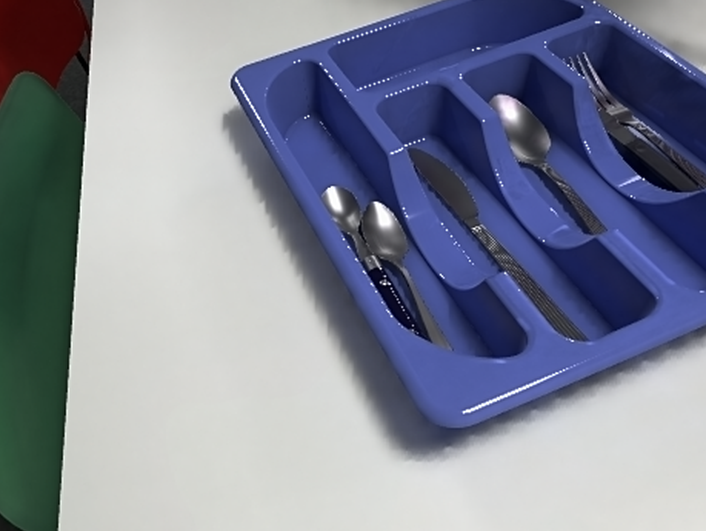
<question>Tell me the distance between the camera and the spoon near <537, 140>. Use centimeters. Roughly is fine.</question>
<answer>49</answer>
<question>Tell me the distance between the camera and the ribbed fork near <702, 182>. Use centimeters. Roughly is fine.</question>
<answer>44</answer>
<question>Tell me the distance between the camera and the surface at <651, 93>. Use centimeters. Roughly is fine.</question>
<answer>49</answer>
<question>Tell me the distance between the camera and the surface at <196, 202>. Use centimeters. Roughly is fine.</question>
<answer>49</answer>
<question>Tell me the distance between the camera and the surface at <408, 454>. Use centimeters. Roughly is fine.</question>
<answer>34</answer>
